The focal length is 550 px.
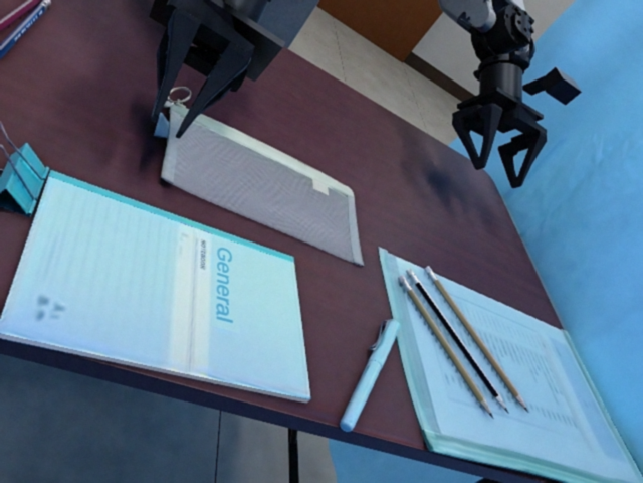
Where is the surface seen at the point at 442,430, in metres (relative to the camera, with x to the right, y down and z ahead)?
(0.103, 0.161, 0.470)

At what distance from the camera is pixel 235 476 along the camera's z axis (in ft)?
3.79

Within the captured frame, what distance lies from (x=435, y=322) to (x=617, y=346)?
0.28 m

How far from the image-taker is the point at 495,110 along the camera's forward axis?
68.9cm

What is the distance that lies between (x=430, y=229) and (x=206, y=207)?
334 millimetres

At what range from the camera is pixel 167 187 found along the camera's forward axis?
46.8 cm

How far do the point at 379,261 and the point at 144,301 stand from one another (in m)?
0.28

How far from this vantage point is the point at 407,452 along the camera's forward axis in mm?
445

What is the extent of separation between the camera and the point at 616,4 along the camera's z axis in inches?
33.32

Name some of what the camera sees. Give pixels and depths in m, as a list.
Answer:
- paper notebook (117, 299): 0.362 m
- natural wood-coloured pencil (433, 279): 0.618 m
- sharp black pencil (479, 369): 0.552 m
- teal binder clip (23, 199): 0.365 m
- blue pencil (5, 47): 0.452 m
- mesh pen pouch (323, 206): 0.582 m

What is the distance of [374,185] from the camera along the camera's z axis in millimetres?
698

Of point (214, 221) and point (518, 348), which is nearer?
point (214, 221)

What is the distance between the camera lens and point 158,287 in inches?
15.26

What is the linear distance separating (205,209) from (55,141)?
12.7 centimetres

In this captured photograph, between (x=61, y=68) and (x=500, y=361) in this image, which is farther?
(x=500, y=361)

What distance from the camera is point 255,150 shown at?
57.1 centimetres

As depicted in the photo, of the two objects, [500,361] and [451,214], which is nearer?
[500,361]

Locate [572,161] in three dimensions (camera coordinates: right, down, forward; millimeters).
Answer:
(383, -122, 839)
